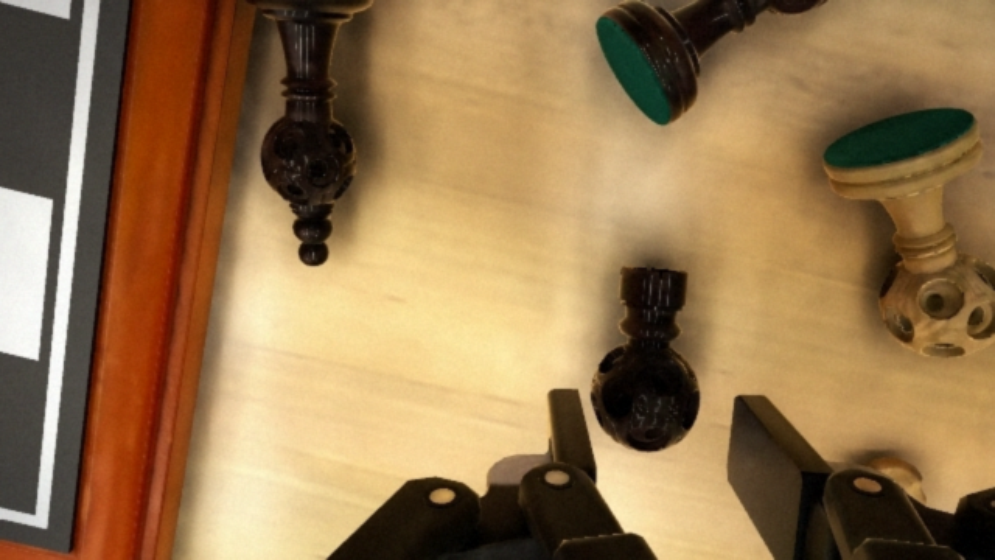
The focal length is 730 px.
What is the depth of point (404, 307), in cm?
19.0
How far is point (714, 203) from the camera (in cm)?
18.1
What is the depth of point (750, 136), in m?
0.18
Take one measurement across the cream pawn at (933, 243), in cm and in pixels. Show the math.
Real size ~ 5.7 cm
Opposite edges: (891, 116), (970, 353)
Apparent size = sqrt((970 - 891)**2 + (353 - 116)**2) = 250 px
